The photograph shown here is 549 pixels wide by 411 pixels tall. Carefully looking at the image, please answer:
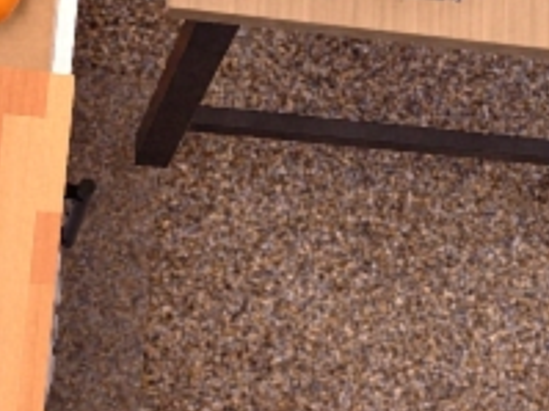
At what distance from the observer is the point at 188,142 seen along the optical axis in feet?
6.265

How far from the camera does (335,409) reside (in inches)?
73.69

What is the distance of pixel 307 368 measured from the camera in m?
1.877

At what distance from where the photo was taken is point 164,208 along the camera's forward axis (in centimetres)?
188.8

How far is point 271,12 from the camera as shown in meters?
1.395

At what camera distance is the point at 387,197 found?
1.935 m
